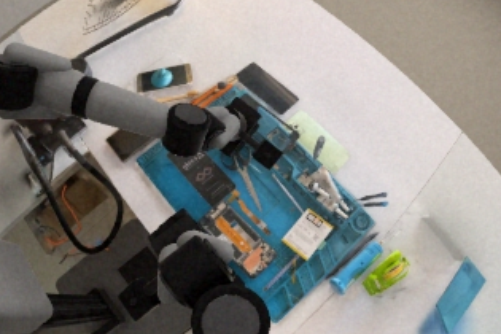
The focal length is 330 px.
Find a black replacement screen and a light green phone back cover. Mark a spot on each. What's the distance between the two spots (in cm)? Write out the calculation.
Black replacement screen: pixel (196, 172), depth ≈ 71.4 cm
Light green phone back cover: pixel (339, 153), depth ≈ 73.7 cm
Offset across the image ≈ 32.1 cm
Depth offset = 73.7 - 71.4 = 2.3 cm
Total distance = sqrt(offset across the image^2 + depth offset^2) = sqrt(32.1^2 + 2.3^2) = 32.2 cm
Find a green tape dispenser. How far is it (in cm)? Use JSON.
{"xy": [372, 283], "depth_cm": 60.9}
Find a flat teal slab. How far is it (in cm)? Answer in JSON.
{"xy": [465, 295], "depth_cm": 61.3}
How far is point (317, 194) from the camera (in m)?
0.698
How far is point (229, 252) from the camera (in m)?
0.309
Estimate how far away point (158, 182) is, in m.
0.707
